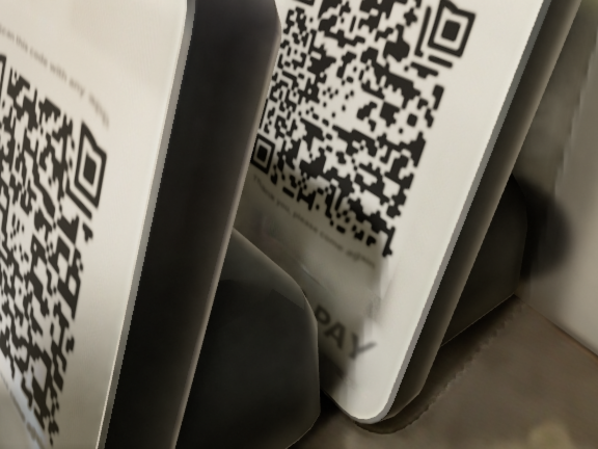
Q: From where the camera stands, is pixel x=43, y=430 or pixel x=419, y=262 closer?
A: Pixel x=43, y=430
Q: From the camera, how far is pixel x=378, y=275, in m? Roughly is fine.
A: 0.17 m
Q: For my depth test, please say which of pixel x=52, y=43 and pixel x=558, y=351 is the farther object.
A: Pixel x=558, y=351
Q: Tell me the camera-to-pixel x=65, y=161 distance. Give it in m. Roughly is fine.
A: 0.12 m
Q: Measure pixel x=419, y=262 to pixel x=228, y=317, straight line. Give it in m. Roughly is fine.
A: 0.05 m
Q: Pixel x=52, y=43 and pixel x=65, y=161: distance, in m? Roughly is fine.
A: 0.02 m
